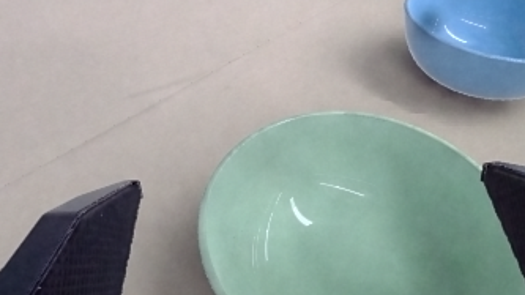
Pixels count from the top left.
- If the hand keeps moving straight where it points, how far until the fingertips are level with the green bowl seen at (413, 227)?
- roughly 9.1 centimetres
- Point (262, 0) or the blue bowl seen at (498, 62): which one is nearer the fingertips?
- the blue bowl seen at (498, 62)
- In order to align with the green bowl seen at (413, 227), should the arm translate left or right?
- right
- Up or down in the image to point at the green bowl seen at (413, 227)?
- down
